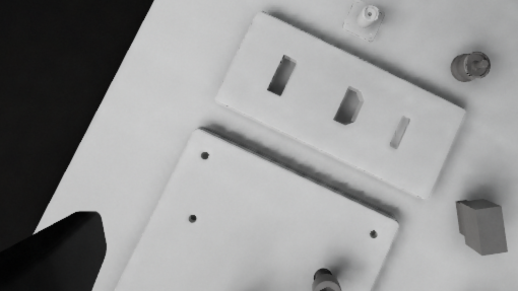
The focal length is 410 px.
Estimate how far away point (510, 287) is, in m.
0.211
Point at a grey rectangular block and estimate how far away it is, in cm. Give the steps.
Location: (484, 218)
Edge pixels: (477, 199), (485, 255)
Size in pixels = √((485 − 477)² + (255 − 199)²) = 57 px
Physical size ≈ 2.5 cm
Distance = focal length × physical size ÷ size in pixels = 410 × 2.5 ÷ 57 = 18.0 cm
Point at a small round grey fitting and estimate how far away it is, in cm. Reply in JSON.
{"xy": [463, 70], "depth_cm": 20.2}
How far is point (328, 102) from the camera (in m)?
0.201
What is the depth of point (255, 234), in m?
0.195
